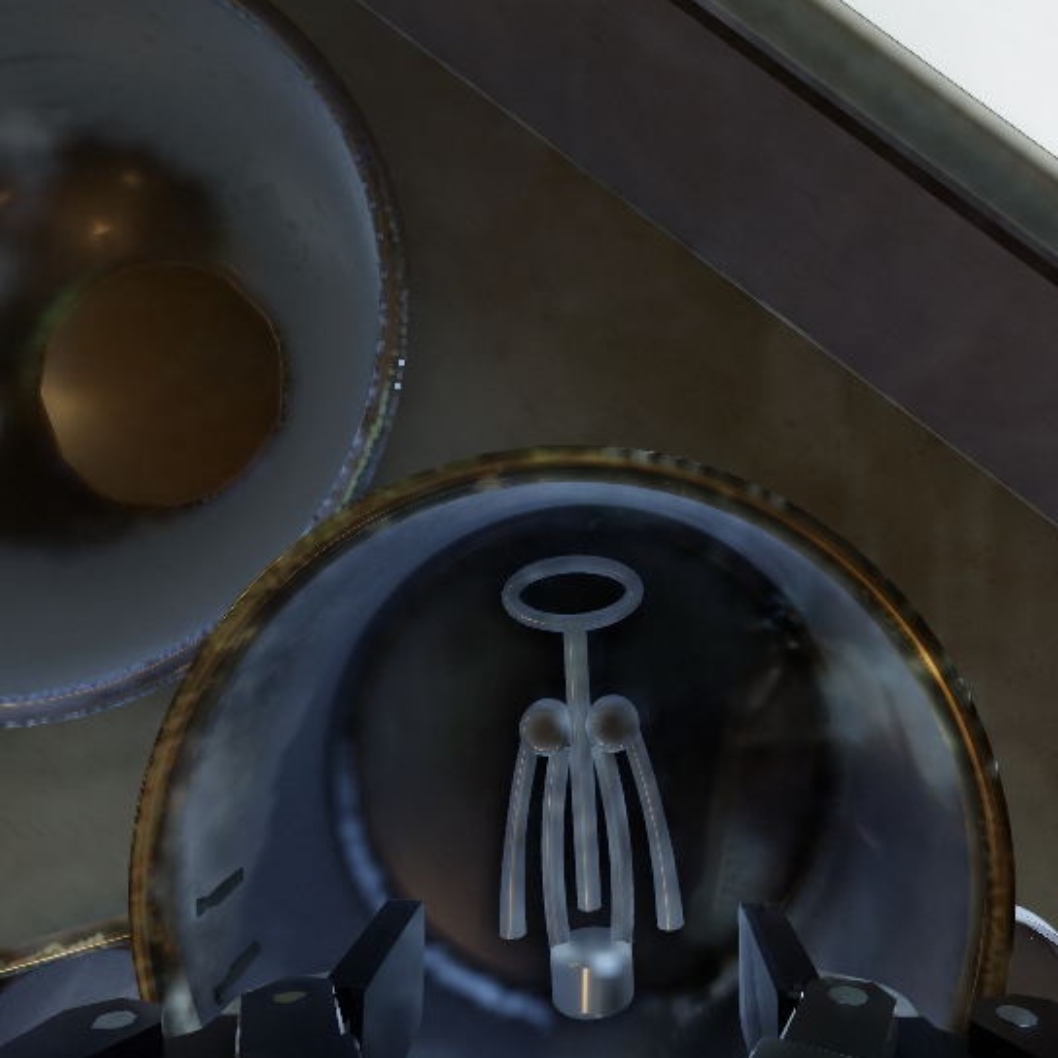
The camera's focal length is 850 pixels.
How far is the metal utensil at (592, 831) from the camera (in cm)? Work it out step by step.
Actual span ≈ 13.1 cm
Edge pixels: (592, 556), (592, 1018)
Span in pixels = 1018 − 556 = 462 px
Distance from the camera = focal length × actual span / span in pixels = 850 × 13.1 / 462 = 24.1 cm
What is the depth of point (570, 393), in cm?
28.1
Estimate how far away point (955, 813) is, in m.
0.18
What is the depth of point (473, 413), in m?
0.28
